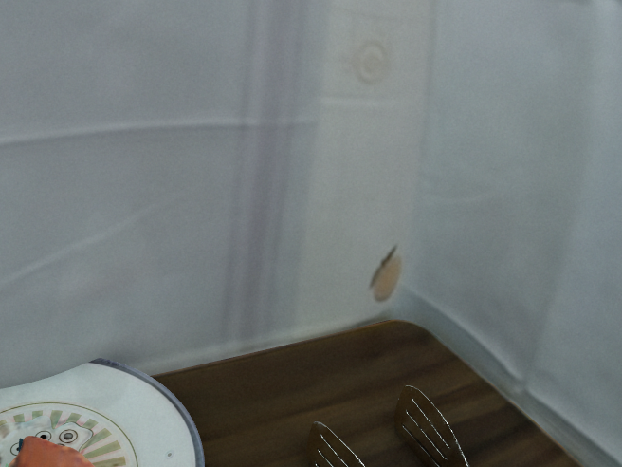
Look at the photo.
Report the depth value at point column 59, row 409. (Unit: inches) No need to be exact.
Point column 59, row 409 sits 11 in from the camera.
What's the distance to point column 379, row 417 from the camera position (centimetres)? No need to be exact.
Point column 379, row 417 sits 33 cm from the camera.
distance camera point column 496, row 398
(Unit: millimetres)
Measured from the camera, point column 496, row 398 is 356 mm away.
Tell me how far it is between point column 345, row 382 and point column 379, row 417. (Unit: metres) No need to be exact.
From point column 345, row 382 to point column 379, row 417 it is 0.04 m.
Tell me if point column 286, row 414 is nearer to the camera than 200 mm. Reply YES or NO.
NO
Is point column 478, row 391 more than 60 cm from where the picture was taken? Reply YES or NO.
NO
